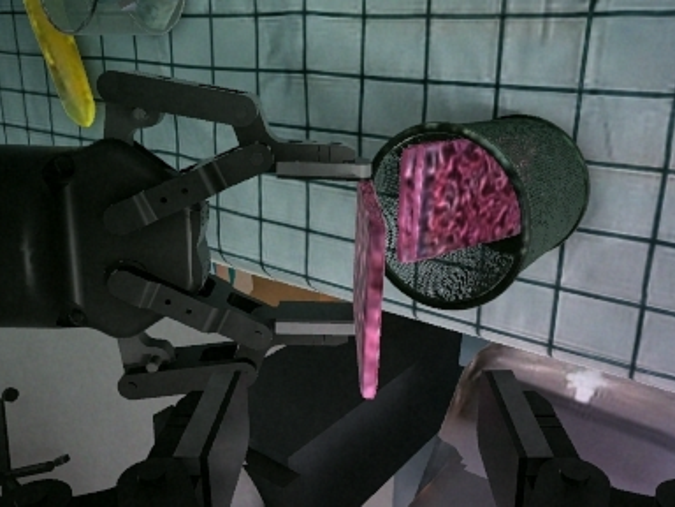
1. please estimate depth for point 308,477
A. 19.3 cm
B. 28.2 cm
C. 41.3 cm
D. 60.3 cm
D. 60.3 cm
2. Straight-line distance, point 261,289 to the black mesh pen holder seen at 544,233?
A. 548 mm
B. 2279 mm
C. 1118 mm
C. 1118 mm
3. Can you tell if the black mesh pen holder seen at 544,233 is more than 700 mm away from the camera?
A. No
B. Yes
A. No
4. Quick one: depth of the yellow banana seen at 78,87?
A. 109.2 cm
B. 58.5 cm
B. 58.5 cm
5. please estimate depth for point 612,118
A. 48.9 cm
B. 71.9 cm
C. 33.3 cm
C. 33.3 cm
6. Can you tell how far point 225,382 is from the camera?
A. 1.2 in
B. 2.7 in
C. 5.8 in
C. 5.8 in
